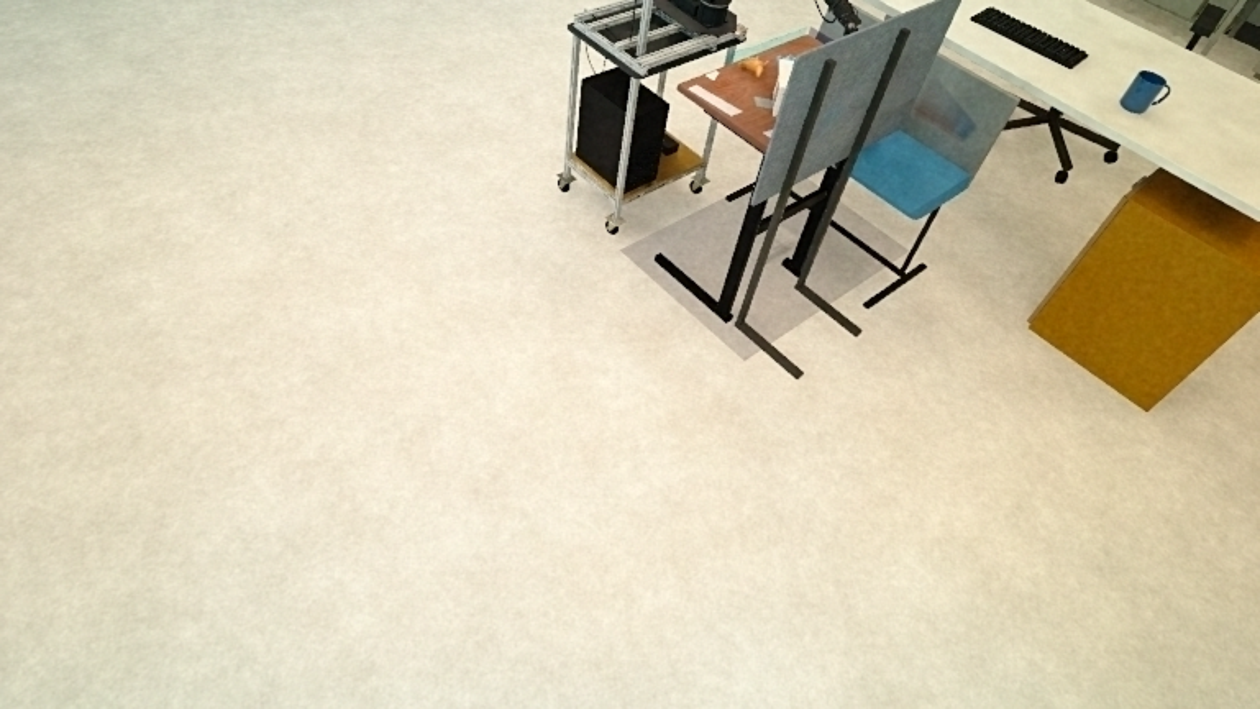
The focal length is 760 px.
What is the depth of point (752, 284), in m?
2.329
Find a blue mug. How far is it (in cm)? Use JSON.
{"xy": [1141, 96], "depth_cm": 219.0}
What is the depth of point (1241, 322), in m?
2.138
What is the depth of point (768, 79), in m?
2.225
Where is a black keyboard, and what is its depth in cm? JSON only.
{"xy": [1026, 38], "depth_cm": 241.7}
